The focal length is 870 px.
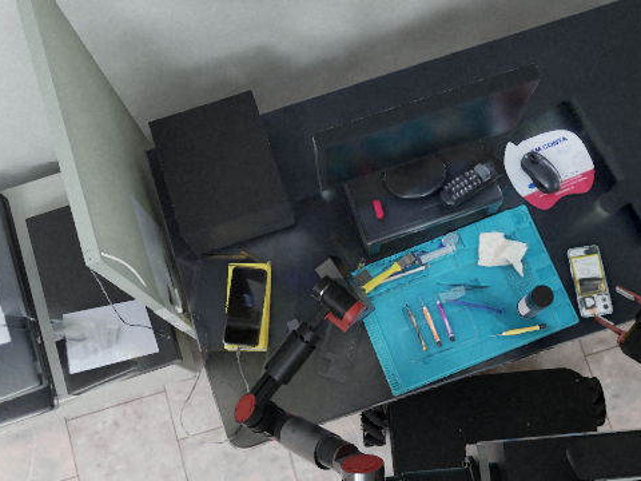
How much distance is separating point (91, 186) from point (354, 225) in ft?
2.48

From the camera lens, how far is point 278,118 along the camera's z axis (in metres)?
2.15

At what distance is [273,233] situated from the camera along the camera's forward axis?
6.832 feet

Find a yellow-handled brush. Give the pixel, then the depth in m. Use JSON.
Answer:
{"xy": [397, 263], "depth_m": 2.031}

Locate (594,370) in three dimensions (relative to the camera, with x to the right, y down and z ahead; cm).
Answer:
(84.9, 40.3, 267.4)

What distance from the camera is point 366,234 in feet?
6.44

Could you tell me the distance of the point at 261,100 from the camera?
2515 mm

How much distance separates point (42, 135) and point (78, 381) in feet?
2.13

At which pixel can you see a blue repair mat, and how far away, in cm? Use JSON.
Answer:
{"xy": [407, 373], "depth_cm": 199.1}

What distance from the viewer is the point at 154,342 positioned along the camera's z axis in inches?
86.02

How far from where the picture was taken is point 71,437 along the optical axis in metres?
2.69

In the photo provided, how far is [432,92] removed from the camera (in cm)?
215.1

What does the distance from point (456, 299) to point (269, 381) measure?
1.845ft

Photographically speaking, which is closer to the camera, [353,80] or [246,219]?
[246,219]

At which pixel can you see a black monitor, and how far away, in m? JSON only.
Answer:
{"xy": [407, 171], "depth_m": 1.984}

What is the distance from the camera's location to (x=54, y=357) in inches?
88.40

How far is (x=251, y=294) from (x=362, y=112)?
538 millimetres

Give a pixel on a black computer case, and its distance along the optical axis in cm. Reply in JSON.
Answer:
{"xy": [237, 195], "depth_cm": 190.4}

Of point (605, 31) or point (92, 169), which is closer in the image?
point (92, 169)

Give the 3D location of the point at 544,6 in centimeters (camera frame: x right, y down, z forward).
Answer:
(65.0, -68.1, 251.5)

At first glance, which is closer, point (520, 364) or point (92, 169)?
point (92, 169)
